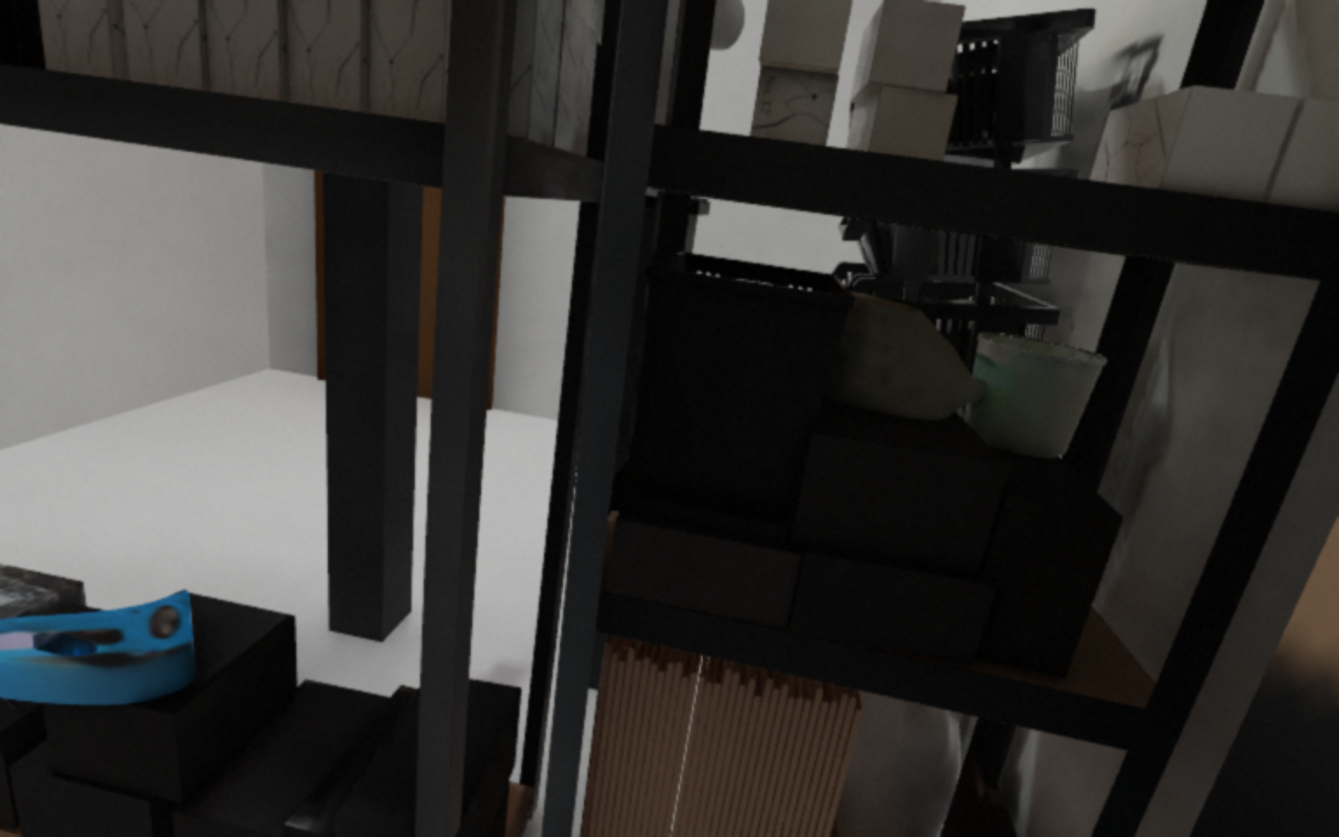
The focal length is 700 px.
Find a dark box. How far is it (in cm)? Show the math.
Location: (900, 478)
Opposite edges: (802, 464), (1000, 499)
Span in the image = sqrt((1000 - 802)^2 + (499 - 464)^2) = 201 px
True span ≈ 18.9 cm
Depth = focal length * true span / span in the image = 700 * 18.9 / 201 = 65.8 cm
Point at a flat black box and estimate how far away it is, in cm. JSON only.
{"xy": [257, 792], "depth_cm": 92.9}
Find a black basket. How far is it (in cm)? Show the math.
Location: (700, 442)
Opposite edges: (645, 371), (822, 398)
Span in the image = sqrt((822 - 645)^2 + (398 - 371)^2) = 179 px
True span ≈ 17.3 cm
Depth = focal length * true span / span in the image = 700 * 17.3 / 179 = 67.7 cm
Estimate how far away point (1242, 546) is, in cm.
60.9
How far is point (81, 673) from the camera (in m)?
0.839
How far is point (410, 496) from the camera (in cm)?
170.9
